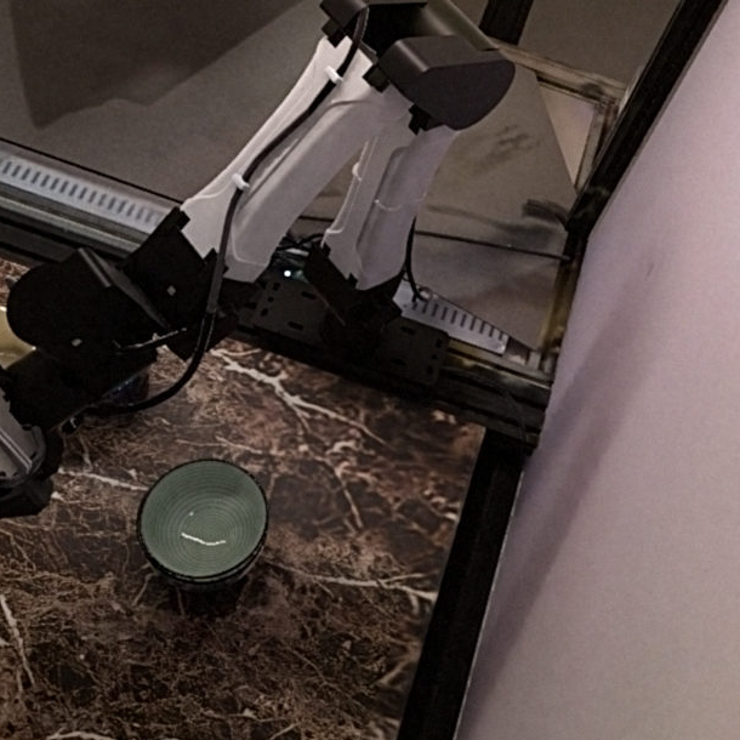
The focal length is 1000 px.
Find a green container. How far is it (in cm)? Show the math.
Pixel: (195, 541)
Endpoints: (158, 565), (250, 473)
Apparent size = sqrt((250 - 158)^2 + (565 - 473)^2) = 130 px
True size: about 11.2 cm
Depth = focal length * true size / apparent size = 1000 * 11.2 / 130 = 86.2 cm
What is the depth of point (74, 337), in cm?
64.9
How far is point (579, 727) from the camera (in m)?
0.575
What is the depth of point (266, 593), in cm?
92.0
